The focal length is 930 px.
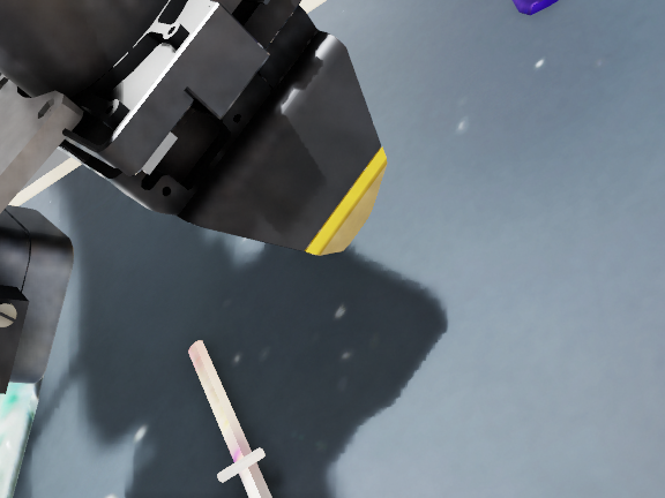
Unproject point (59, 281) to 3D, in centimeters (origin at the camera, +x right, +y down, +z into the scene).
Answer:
(-7.1, 0.9, 23.8)

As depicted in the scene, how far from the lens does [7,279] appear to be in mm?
230

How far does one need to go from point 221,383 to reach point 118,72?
194mm

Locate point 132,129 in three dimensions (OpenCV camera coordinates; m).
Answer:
(-0.043, -0.025, 0.195)

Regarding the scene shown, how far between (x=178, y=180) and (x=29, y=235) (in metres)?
0.041

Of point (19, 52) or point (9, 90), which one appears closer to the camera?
point (19, 52)

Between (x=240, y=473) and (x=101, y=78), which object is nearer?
(x=101, y=78)

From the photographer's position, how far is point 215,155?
0.763 feet

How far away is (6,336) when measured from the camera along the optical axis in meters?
0.222

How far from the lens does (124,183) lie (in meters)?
0.220

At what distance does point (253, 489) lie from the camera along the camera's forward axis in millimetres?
336

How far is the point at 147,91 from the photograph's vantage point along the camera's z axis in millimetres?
196

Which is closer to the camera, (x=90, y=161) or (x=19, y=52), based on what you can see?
(x=19, y=52)

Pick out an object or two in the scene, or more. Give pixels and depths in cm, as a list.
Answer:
- long wooden stick (223,405): 37.3 cm

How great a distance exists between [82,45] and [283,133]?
0.053 m

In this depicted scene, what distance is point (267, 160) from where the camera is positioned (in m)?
0.233

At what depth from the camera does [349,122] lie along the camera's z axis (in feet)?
0.801

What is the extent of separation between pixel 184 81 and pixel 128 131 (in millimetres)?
16
